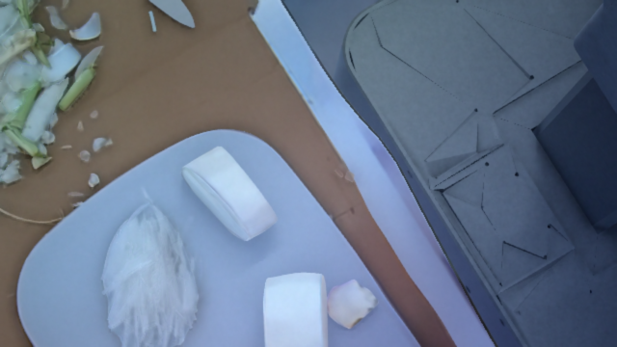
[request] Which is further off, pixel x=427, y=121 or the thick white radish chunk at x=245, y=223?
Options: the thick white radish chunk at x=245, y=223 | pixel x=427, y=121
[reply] pixel x=427, y=121
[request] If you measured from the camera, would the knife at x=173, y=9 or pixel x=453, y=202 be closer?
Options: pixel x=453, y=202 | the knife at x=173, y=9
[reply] the knife at x=173, y=9
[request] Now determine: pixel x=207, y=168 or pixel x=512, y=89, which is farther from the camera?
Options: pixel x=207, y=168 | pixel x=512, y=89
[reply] pixel x=512, y=89
